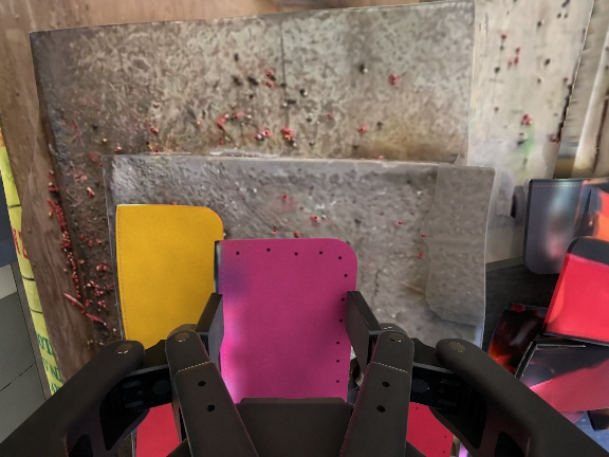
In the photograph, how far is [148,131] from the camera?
200 mm

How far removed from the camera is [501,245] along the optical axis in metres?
0.27

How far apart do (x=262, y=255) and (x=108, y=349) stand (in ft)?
0.24

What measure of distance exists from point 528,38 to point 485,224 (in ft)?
0.49

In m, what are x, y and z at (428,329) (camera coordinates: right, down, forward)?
(0.085, 0.071, 0.218)

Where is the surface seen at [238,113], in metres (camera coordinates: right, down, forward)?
(-0.047, -0.080, 0.202)

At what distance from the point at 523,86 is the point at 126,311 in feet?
1.10

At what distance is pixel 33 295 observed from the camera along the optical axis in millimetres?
240

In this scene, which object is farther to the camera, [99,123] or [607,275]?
[607,275]

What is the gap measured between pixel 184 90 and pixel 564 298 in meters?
0.29

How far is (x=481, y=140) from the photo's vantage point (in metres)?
0.25

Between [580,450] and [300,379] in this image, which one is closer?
[580,450]

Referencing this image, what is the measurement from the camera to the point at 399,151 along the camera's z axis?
0.22m

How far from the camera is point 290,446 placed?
0.229 ft

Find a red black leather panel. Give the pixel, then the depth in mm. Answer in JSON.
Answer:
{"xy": [590, 308], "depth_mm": 218}

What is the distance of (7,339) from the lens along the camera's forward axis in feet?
3.13

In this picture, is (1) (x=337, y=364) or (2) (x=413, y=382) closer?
(2) (x=413, y=382)

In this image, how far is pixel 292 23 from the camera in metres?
0.19
